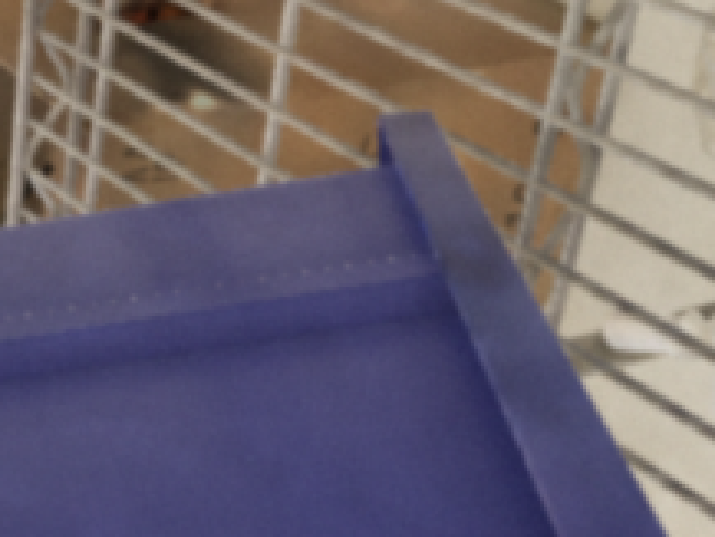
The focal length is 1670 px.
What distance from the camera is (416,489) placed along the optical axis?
0.903 feet

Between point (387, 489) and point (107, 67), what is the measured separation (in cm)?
38.6

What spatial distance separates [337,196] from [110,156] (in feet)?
2.196

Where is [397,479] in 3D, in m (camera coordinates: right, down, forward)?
(0.006, 0.035, 0.279)

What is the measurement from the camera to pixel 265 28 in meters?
1.253

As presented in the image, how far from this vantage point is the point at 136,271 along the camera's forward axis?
38.5 cm

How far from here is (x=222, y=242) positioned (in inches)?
15.62

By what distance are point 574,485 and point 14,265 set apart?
190 mm

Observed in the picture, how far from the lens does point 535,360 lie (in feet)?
0.960

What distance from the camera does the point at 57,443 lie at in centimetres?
30.7

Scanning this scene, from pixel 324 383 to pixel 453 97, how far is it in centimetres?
94.5

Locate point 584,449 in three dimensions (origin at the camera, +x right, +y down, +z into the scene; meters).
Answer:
(0.035, 0.028, 0.261)

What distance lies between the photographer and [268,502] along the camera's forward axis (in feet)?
0.908

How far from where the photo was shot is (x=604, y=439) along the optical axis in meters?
0.264

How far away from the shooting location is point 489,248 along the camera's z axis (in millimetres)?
345

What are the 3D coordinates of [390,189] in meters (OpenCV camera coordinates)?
(0.008, -0.020, 0.418)
